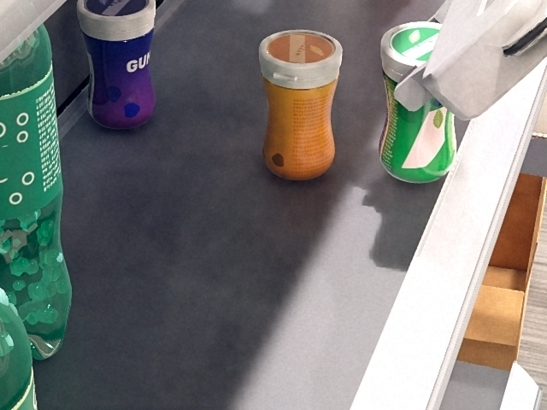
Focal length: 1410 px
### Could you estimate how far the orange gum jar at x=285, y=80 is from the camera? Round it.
About 0.85 metres.

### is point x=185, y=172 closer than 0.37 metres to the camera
No.

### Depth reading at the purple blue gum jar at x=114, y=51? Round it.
About 0.91 metres.

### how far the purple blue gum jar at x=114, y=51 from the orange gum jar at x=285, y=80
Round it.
Straight line: 0.13 metres.

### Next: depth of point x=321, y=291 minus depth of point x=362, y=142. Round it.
Depth difference is -0.14 metres.

